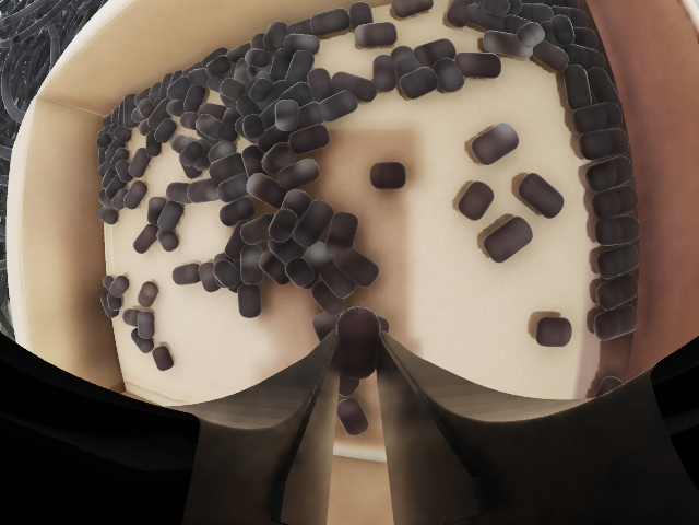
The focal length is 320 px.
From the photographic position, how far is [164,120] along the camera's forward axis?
217 mm

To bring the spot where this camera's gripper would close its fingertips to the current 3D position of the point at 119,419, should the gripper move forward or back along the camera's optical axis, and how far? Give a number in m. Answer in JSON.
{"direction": "back", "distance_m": 0.091}

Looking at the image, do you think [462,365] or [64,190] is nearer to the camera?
[462,365]

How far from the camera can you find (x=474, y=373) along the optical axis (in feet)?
0.563

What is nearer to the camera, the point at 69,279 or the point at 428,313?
the point at 428,313

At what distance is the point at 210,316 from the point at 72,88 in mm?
252

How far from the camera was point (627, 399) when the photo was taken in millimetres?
11

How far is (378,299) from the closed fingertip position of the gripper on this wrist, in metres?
0.070

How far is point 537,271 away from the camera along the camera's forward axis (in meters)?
0.158

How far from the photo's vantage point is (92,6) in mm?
264

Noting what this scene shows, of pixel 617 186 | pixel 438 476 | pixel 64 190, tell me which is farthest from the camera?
pixel 64 190

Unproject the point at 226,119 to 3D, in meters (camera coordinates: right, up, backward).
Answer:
(-0.084, 0.097, -0.195)

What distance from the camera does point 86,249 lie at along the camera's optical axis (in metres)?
0.251

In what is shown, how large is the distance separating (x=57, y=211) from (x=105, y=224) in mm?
59

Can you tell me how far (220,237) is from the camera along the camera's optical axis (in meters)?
0.220

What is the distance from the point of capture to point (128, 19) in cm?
13.9

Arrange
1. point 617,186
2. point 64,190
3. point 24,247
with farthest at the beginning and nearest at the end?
point 64,190, point 24,247, point 617,186

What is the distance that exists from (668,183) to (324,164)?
19.6cm

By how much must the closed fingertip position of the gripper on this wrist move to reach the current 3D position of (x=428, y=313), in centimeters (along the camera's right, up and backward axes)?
(4.2, 0.0, -6.0)

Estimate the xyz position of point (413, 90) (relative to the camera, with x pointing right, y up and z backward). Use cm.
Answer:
(3.5, 9.5, -15.9)

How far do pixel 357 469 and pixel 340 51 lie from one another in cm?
27.7

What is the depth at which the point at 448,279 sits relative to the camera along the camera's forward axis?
174mm

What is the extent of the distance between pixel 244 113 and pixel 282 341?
0.508ft

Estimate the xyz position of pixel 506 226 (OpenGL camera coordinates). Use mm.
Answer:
(79, 18, -150)

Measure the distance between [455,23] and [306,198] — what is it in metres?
0.143

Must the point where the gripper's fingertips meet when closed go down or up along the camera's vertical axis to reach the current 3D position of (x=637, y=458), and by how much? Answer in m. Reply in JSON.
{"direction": "up", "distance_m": 0.019}
